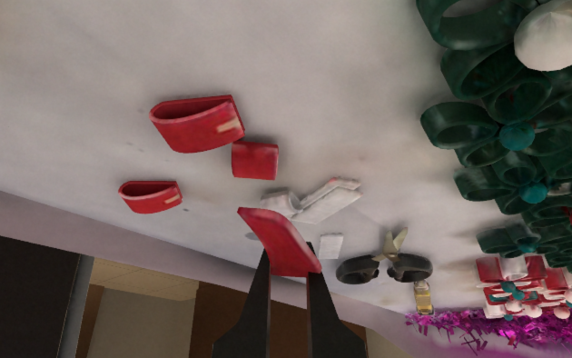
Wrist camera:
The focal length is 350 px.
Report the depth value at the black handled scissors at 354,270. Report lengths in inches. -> 10.0 inches, roughly.
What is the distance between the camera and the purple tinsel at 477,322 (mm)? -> It's roughly 454 millimetres from the lens.
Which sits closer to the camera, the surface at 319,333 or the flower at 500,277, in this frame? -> I'd say the surface at 319,333.
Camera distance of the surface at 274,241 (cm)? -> About 9.5 centimetres.
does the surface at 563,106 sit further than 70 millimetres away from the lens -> yes
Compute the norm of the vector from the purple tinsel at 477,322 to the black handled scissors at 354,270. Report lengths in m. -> Just about 0.307 metres.
